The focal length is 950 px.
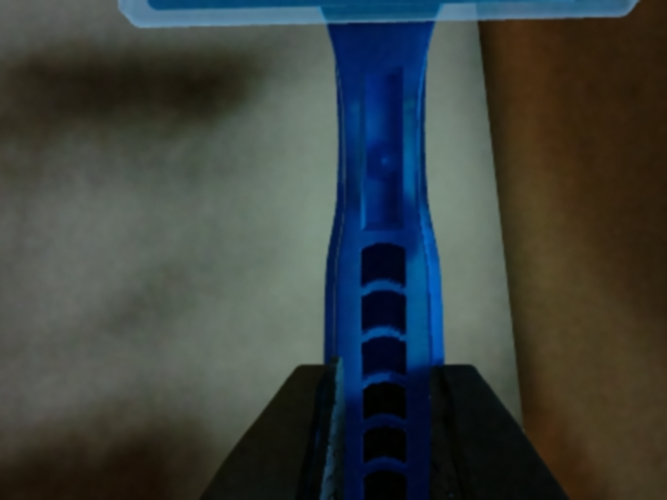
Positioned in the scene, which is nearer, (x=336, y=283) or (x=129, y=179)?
(x=336, y=283)

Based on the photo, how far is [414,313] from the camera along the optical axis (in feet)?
0.290

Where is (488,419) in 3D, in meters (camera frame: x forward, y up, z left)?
(0.077, -0.014, -0.013)

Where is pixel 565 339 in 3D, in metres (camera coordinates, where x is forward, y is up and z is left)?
(0.164, -0.015, -0.040)

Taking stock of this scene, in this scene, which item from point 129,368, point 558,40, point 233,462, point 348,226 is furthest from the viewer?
point 129,368

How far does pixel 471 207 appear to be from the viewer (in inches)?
7.06

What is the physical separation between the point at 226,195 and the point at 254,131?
0.012 metres

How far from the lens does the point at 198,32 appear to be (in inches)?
6.40

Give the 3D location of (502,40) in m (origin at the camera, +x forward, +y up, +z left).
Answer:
(0.166, 0.037, -0.030)

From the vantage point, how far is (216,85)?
0.540 feet

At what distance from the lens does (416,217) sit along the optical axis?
3.48 inches

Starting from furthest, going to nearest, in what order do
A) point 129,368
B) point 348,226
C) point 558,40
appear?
point 129,368
point 558,40
point 348,226

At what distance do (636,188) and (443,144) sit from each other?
49mm

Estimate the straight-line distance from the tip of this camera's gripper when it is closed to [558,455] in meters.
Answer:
0.091

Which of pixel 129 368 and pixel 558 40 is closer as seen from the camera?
pixel 558 40

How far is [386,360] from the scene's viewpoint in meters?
0.090

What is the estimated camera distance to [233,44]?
0.164m

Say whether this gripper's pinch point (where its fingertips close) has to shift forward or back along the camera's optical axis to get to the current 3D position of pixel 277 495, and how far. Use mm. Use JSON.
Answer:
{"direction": "back", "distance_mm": 32}

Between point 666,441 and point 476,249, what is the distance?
0.055m

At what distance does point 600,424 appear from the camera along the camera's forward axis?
157 millimetres

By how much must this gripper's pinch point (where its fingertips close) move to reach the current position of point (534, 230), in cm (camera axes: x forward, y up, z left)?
(7.3, 2.0, -3.1)

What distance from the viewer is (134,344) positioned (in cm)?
16.7

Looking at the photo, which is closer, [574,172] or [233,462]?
[233,462]

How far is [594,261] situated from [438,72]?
0.157 feet

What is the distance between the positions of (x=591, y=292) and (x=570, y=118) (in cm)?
2.8

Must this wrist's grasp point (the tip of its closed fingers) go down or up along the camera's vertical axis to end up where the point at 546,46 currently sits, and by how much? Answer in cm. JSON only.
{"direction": "up", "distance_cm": 4.9}

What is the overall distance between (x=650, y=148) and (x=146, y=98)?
83 mm
